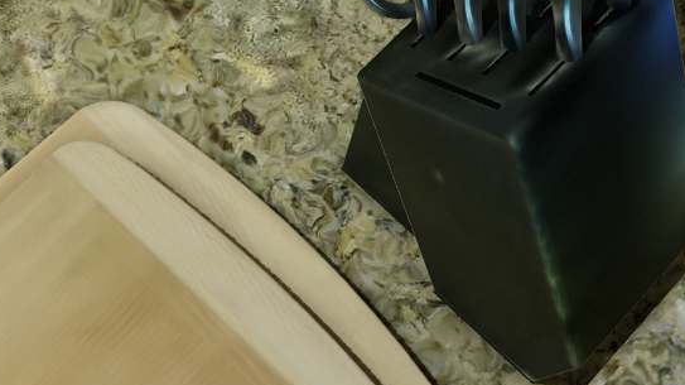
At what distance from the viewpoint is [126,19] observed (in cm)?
106.2

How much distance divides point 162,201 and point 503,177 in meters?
0.23

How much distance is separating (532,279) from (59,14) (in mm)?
346

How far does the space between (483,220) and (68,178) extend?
246mm

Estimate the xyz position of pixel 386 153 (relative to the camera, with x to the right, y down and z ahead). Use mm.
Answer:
(24, -22, 945)

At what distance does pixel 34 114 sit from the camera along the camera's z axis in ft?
3.38

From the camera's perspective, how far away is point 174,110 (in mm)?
1048

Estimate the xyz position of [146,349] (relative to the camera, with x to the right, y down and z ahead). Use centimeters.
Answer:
(-11.1, 8.9, 96.0)

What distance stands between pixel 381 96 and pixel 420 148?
3.6 centimetres

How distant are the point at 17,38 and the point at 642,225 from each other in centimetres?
39.6

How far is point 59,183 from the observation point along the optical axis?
983 millimetres

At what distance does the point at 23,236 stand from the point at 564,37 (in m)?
0.33

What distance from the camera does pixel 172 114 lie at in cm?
104.6

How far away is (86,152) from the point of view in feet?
3.26

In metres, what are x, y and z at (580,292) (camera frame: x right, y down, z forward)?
(0.130, 0.055, 0.937)

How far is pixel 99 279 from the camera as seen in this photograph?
3.176 feet

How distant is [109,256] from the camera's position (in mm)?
974

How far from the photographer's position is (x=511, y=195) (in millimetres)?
875
